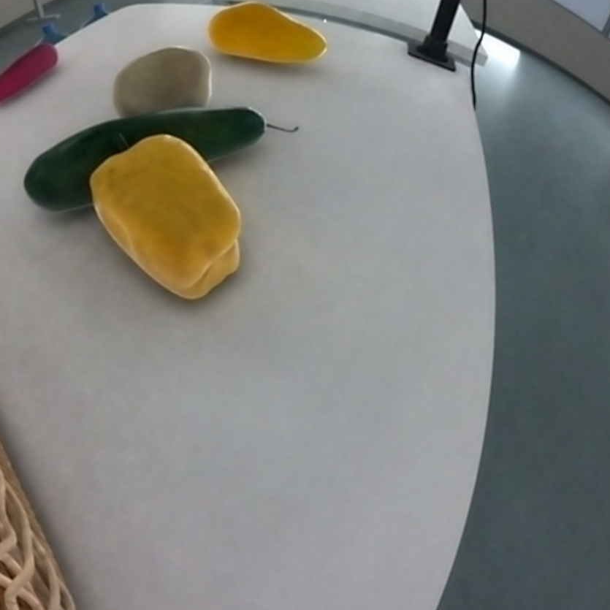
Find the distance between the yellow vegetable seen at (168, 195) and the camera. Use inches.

roughly 5.7 inches

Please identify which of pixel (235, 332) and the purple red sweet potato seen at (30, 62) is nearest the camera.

pixel (235, 332)

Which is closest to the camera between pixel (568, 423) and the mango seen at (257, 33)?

the mango seen at (257, 33)

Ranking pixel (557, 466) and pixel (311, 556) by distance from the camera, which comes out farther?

pixel (557, 466)

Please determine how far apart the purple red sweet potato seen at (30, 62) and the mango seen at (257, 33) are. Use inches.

roughly 10.5 inches

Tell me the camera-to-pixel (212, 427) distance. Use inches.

roughly 6.0 inches

